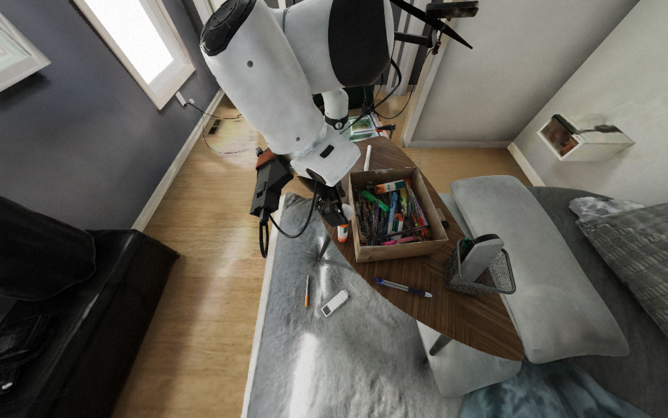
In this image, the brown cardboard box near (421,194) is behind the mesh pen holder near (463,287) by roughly 12.8 cm.
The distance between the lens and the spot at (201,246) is 158.1 cm.
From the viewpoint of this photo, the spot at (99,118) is 137.6 cm away.
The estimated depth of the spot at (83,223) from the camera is 128.1 cm.
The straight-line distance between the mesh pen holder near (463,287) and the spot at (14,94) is 220.8 cm.
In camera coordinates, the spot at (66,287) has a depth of 98.6 cm.
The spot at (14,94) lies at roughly 104.6 cm from the camera.
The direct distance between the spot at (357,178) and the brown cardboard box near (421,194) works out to 18.5 cm.
